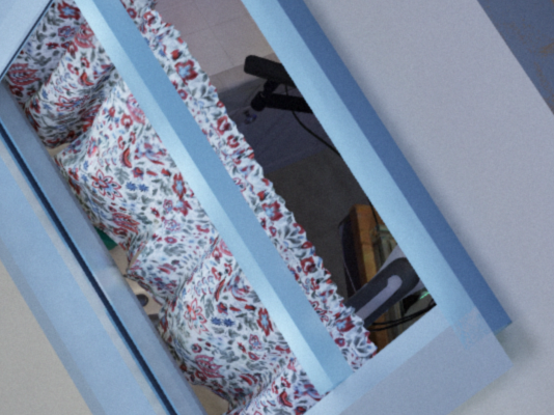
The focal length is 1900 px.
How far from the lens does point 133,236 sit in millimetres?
3286

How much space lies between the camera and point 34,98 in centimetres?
328.0

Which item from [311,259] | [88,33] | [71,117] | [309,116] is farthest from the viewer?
[309,116]

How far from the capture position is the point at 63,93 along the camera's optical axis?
3.204m

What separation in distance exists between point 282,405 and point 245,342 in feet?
0.425

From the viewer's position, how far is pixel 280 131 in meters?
4.733

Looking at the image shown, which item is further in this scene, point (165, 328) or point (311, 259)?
point (165, 328)

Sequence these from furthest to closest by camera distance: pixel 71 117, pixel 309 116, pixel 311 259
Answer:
pixel 309 116 → pixel 71 117 → pixel 311 259

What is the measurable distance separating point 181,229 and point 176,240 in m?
0.035

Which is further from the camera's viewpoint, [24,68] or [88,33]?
[24,68]

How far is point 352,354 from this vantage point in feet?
9.447

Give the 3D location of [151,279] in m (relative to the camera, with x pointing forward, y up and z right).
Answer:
(3.272, -0.124, -0.215)

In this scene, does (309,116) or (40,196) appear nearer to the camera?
(40,196)

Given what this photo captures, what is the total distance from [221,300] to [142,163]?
0.851 feet

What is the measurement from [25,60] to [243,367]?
0.655 metres

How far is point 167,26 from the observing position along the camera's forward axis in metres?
2.949

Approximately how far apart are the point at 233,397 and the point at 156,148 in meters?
0.484

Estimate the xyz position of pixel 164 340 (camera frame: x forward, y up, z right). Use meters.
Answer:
(3.265, -0.229, -0.193)

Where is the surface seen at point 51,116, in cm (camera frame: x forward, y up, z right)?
(327.9, 15.6, -38.9)

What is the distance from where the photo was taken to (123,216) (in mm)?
3259

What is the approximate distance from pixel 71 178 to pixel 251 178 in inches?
20.19

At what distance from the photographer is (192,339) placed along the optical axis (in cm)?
317.7

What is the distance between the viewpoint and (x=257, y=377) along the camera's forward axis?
3.175 meters
